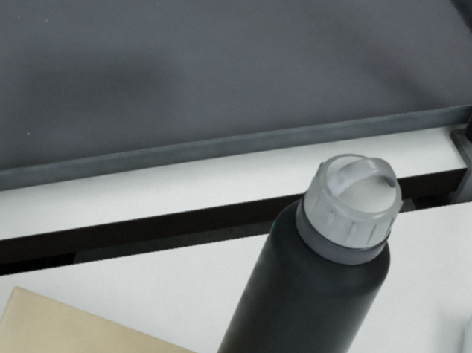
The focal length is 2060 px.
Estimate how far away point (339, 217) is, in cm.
114.1
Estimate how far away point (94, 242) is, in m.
1.447
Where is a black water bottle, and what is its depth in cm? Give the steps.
Position in the image: (295, 308)
Edge pixels: (237, 303), (347, 352)
Apparent size = sqrt((347 - 237)**2 + (352 - 303)**2) = 120 px
Actual size ~ 7.2 cm
Distance from the camera = focal length * actual size / apparent size = 2060 * 7.2 / 120 = 123.6 cm
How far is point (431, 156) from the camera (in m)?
1.561
